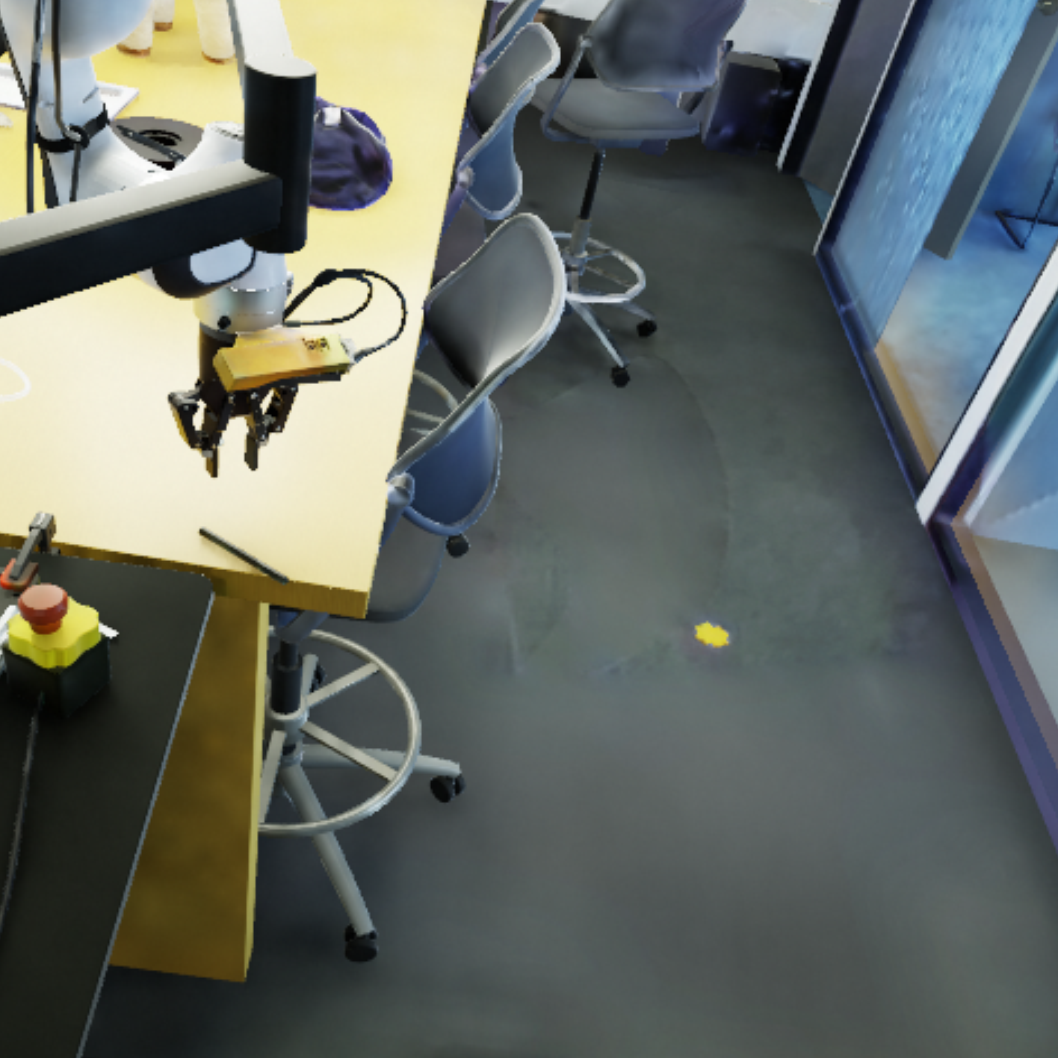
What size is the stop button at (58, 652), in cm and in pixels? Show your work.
Real size ~ 10.9 cm
Edge pixels: (7, 624), (109, 681)
Size in pixels = sqrt((109 - 7)**2 + (681 - 624)**2) = 117 px
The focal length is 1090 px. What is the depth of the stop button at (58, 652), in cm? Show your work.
Distance = focal length * real size / size in pixels = 1090 * 10.9 / 117 = 101.5 cm
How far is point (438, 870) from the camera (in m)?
2.105
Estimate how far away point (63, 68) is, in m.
0.857
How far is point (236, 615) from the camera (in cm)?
129.2
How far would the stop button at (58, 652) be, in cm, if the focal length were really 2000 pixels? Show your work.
Distance = focal length * real size / size in pixels = 2000 * 10.9 / 117 = 186.3 cm
